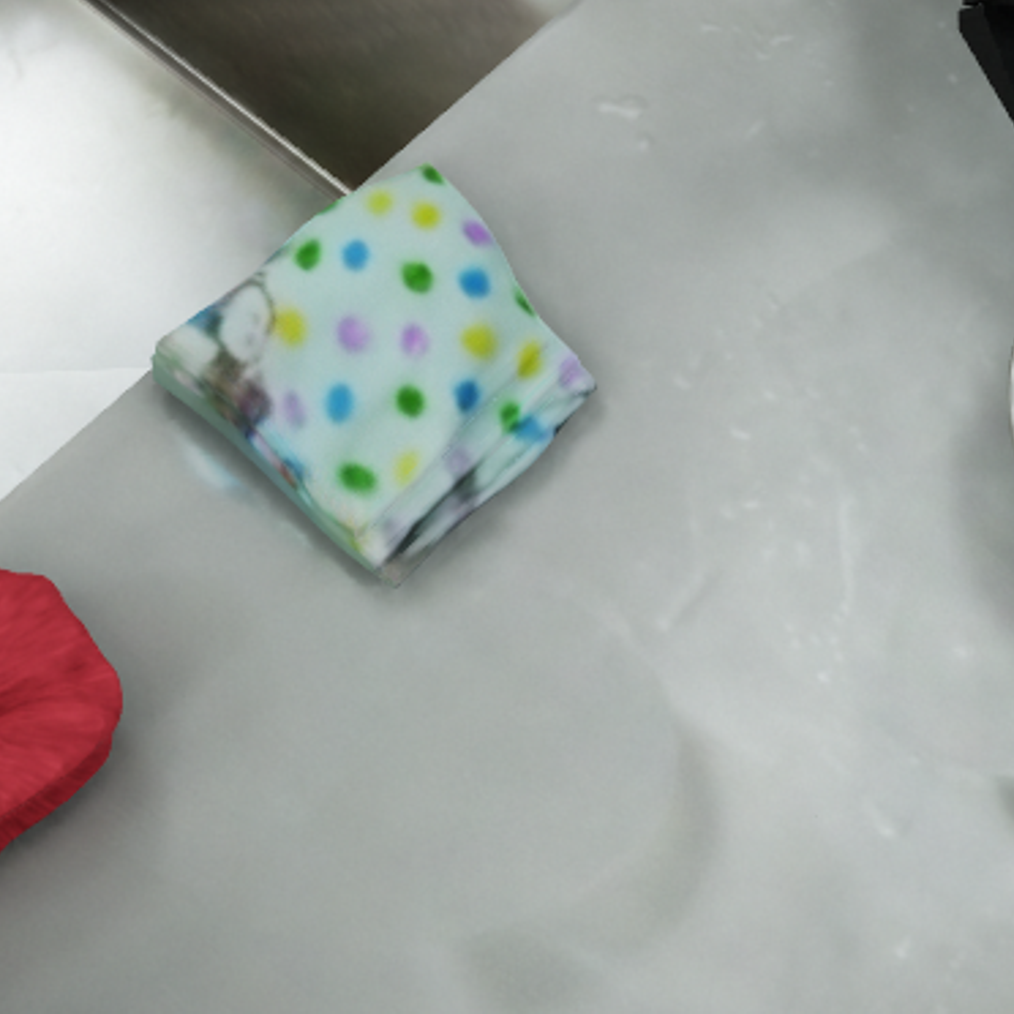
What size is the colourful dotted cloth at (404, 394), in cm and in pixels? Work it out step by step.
Physical span: about 10.8 cm
Edges: (275, 252), (496, 495)
Apparent span = sqrt((496 - 275)^2 + (495 - 252)^2) = 328 px
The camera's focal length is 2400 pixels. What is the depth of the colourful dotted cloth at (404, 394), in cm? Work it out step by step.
Depth = focal length * physical span / apparent span = 2400 * 10.8 / 328 = 79.0 cm
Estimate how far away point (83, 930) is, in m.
0.71
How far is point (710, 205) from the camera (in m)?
0.87
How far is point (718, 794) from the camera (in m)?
0.76
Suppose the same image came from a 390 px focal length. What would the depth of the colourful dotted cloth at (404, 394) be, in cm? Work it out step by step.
Depth = focal length * physical span / apparent span = 390 * 10.8 / 328 = 12.8 cm
